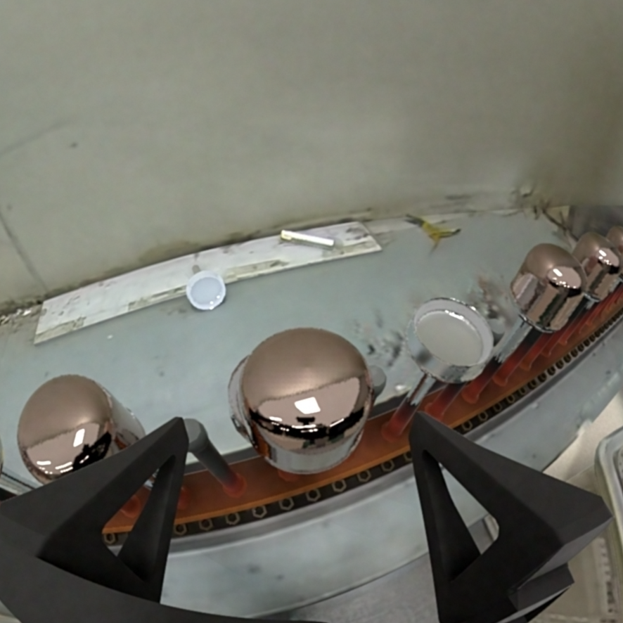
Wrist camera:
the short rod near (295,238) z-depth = 51.3 cm
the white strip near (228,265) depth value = 48.2 cm
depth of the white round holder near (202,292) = 41.3 cm
